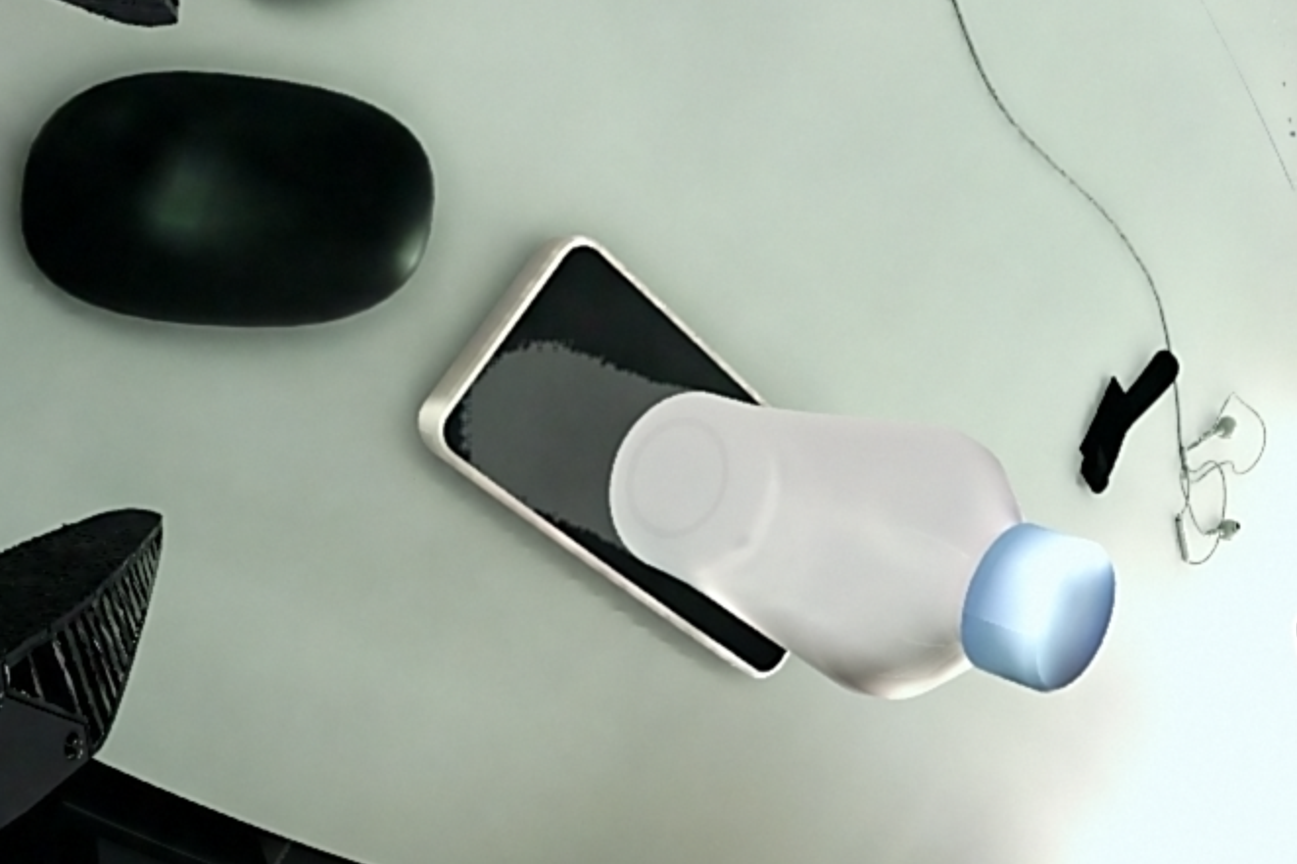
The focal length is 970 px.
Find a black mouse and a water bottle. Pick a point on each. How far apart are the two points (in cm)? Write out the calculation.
Black mouse: at (155, 212), depth ~ 21.2 cm
Water bottle: at (819, 555), depth ~ 19.3 cm
Gap in the image plane ~ 16.4 cm
Depth gap = 21.2 - 19.3 = 1.9 cm
Distance = sqrt(gap in the image plane**2 + depth gap**2) = sqrt(16.4**2 + 1.9**2) = 16.5 cm
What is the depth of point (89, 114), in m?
0.213
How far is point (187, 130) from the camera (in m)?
0.214
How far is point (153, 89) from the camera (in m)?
0.218
